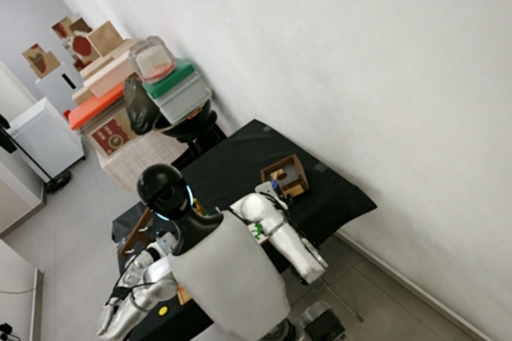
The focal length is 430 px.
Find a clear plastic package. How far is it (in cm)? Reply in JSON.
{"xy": [152, 60], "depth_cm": 238.4}
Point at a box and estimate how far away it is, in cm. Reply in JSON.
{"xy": [177, 107], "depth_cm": 249.0}
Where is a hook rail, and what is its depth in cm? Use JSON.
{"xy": [146, 217], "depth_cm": 151.9}
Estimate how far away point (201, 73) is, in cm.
258.0
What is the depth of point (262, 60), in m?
1.562
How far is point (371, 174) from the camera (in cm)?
140.9
